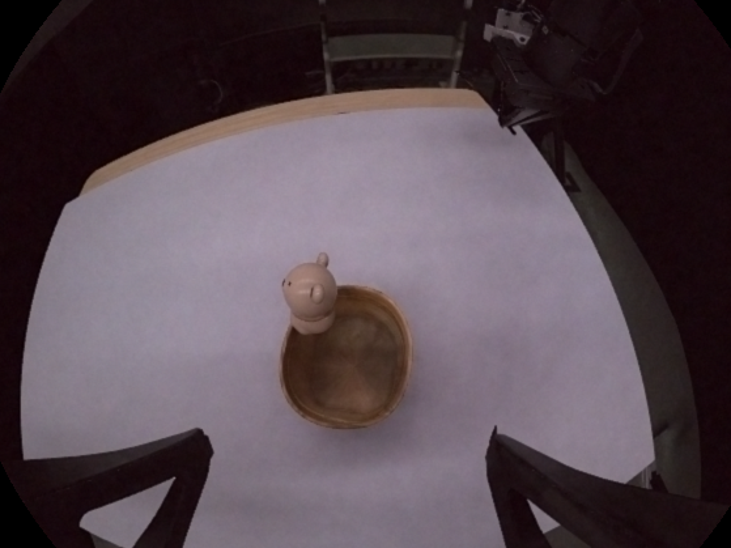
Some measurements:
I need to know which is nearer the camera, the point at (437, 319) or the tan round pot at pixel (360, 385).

Pretty sure it's the tan round pot at pixel (360, 385).

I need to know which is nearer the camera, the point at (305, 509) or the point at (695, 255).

Pretty sure it's the point at (305, 509).

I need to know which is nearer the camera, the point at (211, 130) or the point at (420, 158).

Pretty sure it's the point at (420, 158).

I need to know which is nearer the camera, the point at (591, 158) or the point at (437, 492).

Pretty sure it's the point at (437, 492).

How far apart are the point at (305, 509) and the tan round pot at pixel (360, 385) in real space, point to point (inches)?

About 4.3 inches, straight-line.

